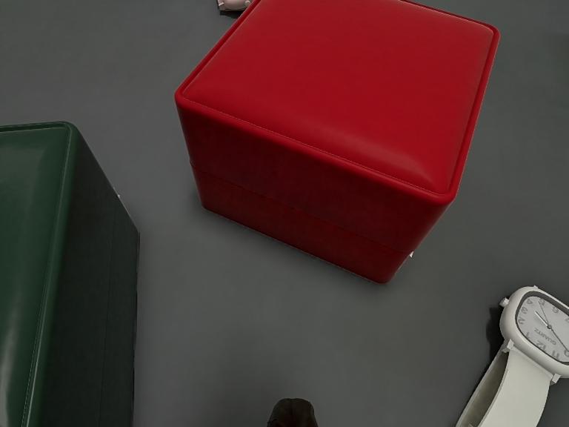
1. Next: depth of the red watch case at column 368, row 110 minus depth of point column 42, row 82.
-11 cm.
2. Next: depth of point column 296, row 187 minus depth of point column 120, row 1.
-14 cm.
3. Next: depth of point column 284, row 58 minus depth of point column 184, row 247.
-5 cm.
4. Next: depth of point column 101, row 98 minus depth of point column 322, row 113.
11 cm.
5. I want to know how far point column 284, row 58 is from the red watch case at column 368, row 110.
4 cm.
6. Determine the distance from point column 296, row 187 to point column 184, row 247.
7 cm.
